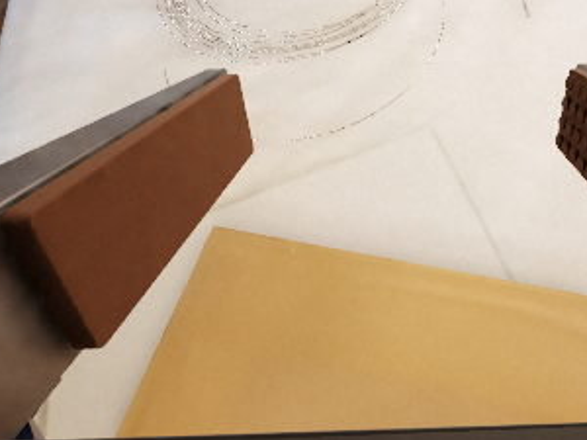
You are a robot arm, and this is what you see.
front-most of the point at x=407, y=433, the point at x=368, y=268: the point at x=407, y=433
3D dist the point at x=368, y=268 to the point at x=411, y=317: 29mm
straight-line distance the point at x=79, y=157 to the point at x=437, y=288: 149mm
the point at x=572, y=153 depth: 65mm
